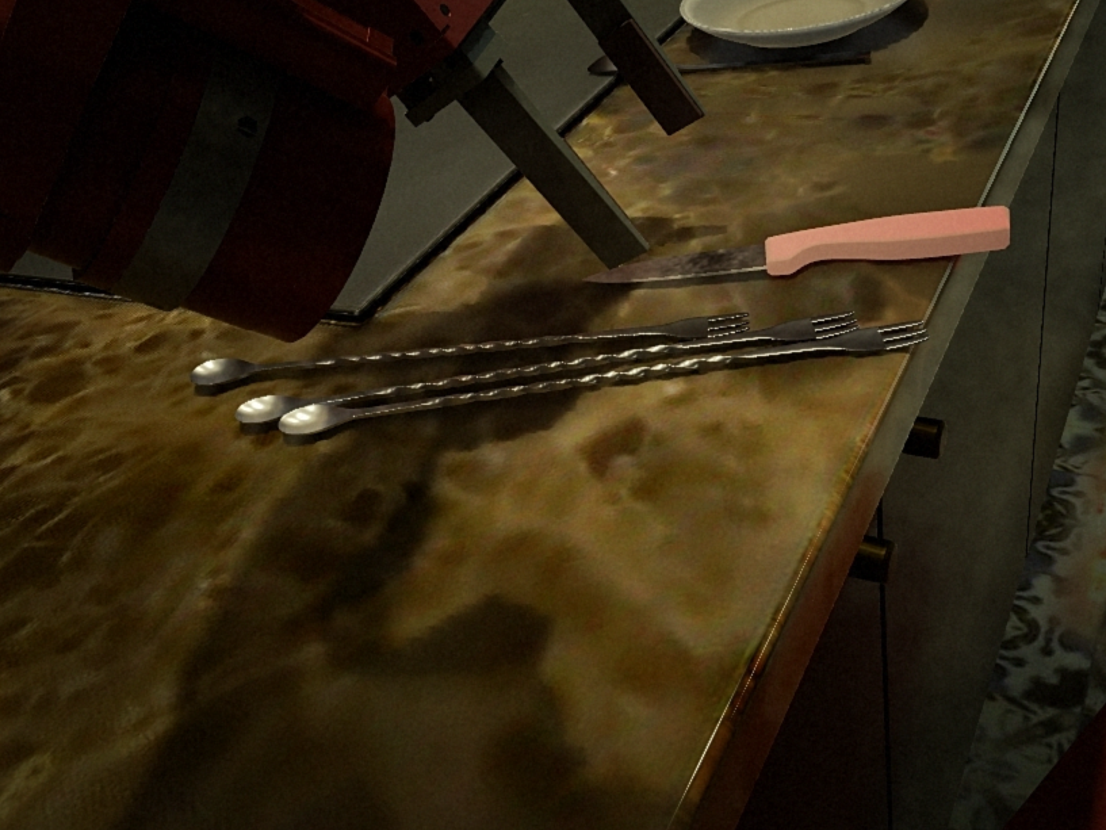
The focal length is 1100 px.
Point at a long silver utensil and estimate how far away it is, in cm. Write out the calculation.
Location: (681, 328)
Opposite edges: (191, 374), (749, 321)
Apparent size = sqrt((749 - 191)^2 + (374 - 321)^2) = 561 px
Physical size ≈ 25.2 cm
Distance from the camera = focal length * physical size / apparent size = 1100 * 25.2 / 561 = 49.4 cm
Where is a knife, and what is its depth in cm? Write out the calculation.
Location: (854, 244)
Opposite edges: (595, 273), (1009, 225)
Apparent size = sqrt((1009 - 595)^2 + (273 - 225)^2) = 417 px
Physical size ≈ 18.0 cm
Distance from the camera = focal length * physical size / apparent size = 1100 * 18.0 / 417 = 47.5 cm
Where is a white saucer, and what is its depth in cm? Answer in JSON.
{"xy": [816, 11], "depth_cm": 74.4}
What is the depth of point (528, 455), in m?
0.409
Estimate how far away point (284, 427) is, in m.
0.446
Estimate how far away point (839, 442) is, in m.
0.384
